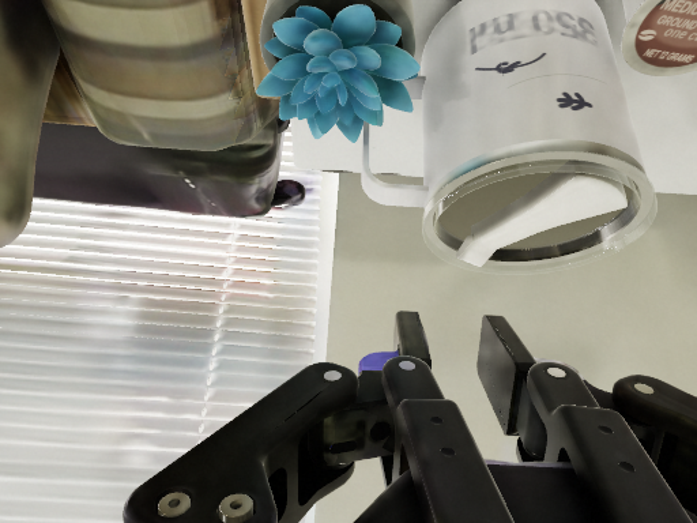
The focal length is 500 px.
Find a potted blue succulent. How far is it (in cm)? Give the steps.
Pixel: (309, 38)
Opposite edges: (269, 71), (418, 71)
Apparent size = 418 - 269 = 149 px
True size: about 5.3 cm
Depth = focal length * true size / apparent size = 500 * 5.3 / 149 = 17.8 cm
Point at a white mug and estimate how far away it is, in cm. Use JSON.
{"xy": [523, 83], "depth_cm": 19.0}
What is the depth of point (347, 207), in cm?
79.6
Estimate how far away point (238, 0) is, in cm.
31.3
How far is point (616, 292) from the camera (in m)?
0.756
